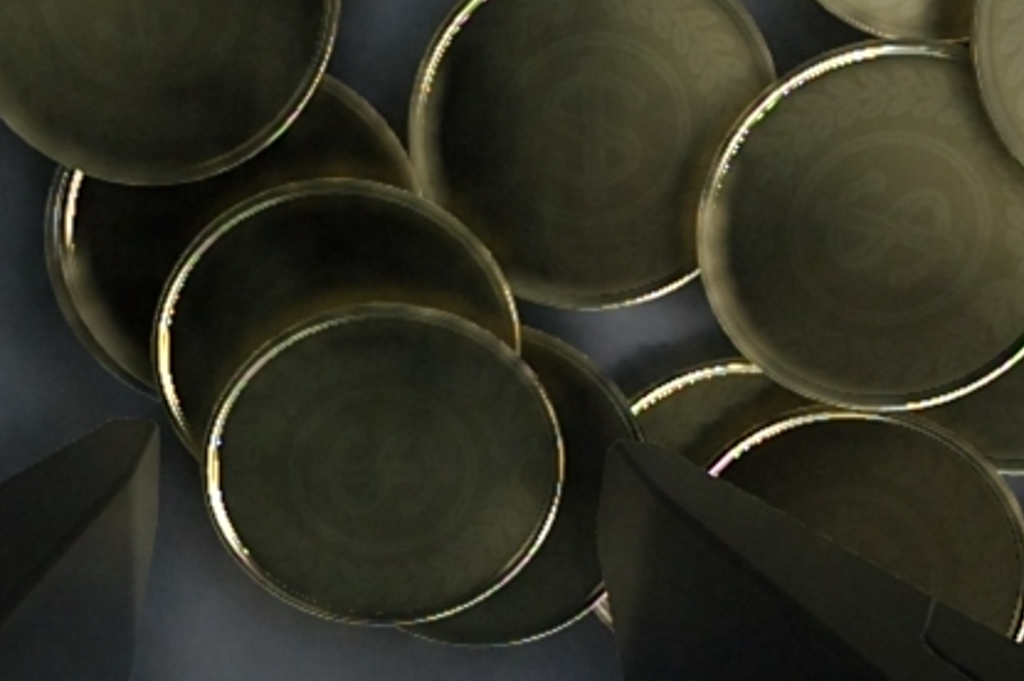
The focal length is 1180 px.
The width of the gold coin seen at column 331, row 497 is 34 mm.
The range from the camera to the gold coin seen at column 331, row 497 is 111 mm.
